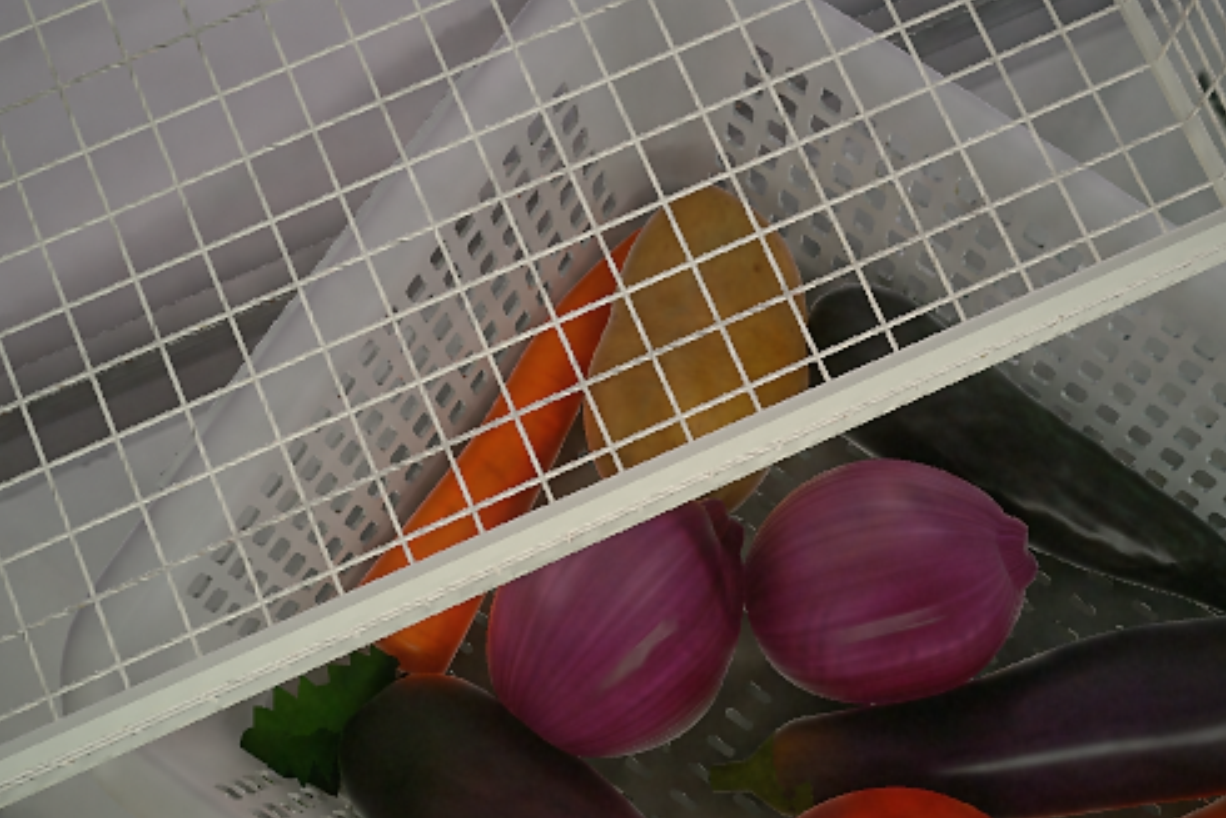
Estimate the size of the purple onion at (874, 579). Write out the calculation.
Actual span ≈ 7.0 cm
Endpoints: (763, 524), (1003, 644)
Span in the image = √((1003 − 763)² + (644 − 524)²) = 268 px
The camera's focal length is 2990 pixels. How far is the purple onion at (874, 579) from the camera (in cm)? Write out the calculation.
Depth = focal length × actual span ÷ span in the image = 2990 × 7.0 ÷ 268 = 78.1 cm
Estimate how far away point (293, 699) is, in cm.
78.4
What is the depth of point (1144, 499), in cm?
81.4
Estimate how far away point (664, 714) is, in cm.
78.0
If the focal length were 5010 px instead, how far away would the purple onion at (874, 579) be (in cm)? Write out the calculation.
Depth = focal length × actual span ÷ span in the image = 5010 × 7.0 ÷ 268 = 130.9 cm
